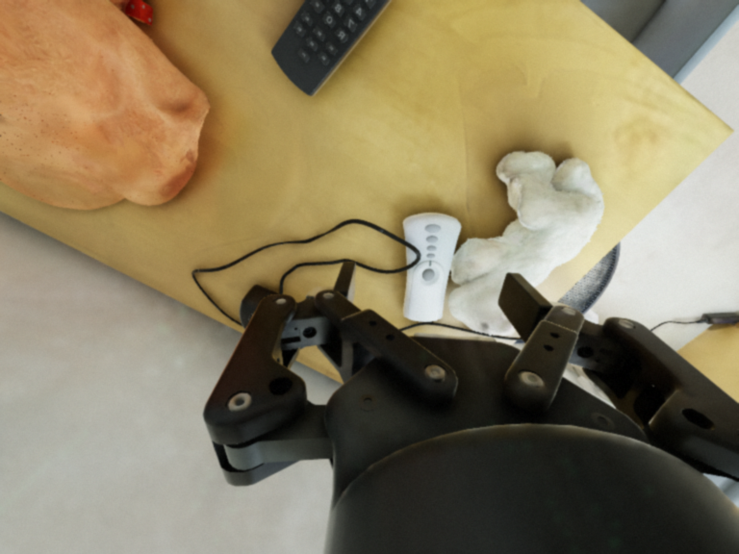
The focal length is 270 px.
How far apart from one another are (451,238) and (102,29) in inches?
13.06

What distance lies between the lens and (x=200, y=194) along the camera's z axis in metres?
0.32

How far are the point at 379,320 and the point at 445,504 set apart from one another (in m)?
0.06

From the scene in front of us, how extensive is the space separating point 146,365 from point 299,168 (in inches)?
11.33

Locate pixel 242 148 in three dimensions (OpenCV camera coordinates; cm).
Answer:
(-14.0, -14.1, 30.0)

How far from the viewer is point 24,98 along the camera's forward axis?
0.640ft

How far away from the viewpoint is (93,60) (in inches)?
8.22

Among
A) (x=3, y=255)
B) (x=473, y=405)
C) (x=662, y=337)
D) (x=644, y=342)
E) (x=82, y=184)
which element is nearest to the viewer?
(x=473, y=405)

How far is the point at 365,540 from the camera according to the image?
3.9cm

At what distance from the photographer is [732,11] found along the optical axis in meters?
0.28

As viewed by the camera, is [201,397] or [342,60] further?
[201,397]

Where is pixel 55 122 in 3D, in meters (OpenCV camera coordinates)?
(-0.254, -0.125, 0.221)

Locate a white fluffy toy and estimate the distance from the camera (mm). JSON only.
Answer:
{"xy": [570, 218], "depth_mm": 223}

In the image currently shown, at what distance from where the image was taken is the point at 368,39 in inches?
9.96

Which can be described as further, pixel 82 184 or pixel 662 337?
pixel 662 337

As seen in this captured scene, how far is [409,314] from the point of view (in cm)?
33.6

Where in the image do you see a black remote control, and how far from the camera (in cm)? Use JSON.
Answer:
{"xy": [333, 24], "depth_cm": 23.0}

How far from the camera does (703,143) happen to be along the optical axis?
0.864 feet

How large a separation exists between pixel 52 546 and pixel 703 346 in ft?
6.06

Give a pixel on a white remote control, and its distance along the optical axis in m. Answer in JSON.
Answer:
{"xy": [425, 234], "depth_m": 0.290}
